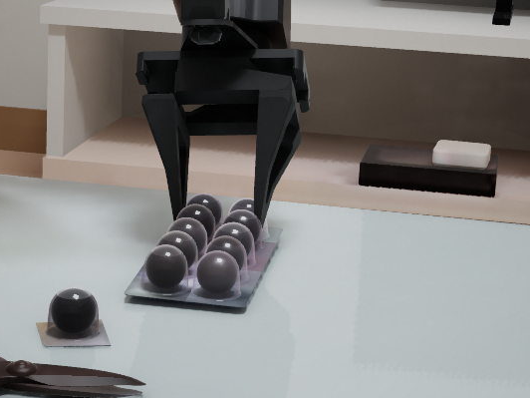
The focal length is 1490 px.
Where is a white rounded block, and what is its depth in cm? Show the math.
Location: (471, 161)
Edges: (433, 152), (490, 157)
Apparent size = sqrt((490 - 433)^2 + (157 - 152)^2) = 57 px
Actual size: about 9.2 cm
Depth = focal length * actual size / apparent size = 1490 * 9.2 / 57 = 240.5 cm
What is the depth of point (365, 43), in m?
2.408
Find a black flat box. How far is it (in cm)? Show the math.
Location: (372, 172)
Edges: (359, 164), (497, 176)
Apparent size = sqrt((497 - 359)^2 + (176 - 164)^2) = 139 px
Actual size: about 22.3 cm
Depth = focal length * actual size / apparent size = 1490 * 22.3 / 139 = 239.0 cm
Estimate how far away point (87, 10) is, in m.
2.490
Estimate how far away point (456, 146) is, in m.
2.479
